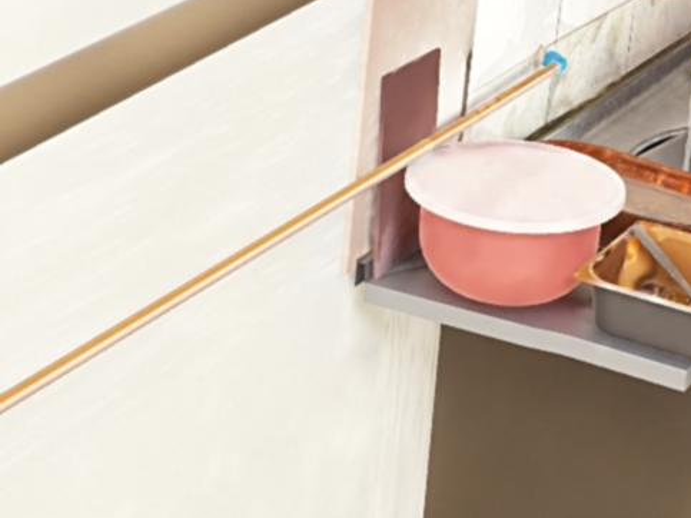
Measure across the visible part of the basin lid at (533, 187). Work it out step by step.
Actual size ≈ 34.7 cm
Edge pixels: (404, 178), (624, 194)
Apparent size = sqrt((624 - 404)^2 + (194 - 178)^2) = 221 px
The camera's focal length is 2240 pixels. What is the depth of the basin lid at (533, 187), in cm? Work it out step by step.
Distance = focal length * actual size / apparent size = 2240 * 34.7 / 221 = 351.7 cm
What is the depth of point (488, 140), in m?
3.702
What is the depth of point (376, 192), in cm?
355.1
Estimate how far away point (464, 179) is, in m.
3.541
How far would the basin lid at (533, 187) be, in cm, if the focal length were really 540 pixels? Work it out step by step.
Distance = focal length * actual size / apparent size = 540 * 34.7 / 221 = 84.8 cm
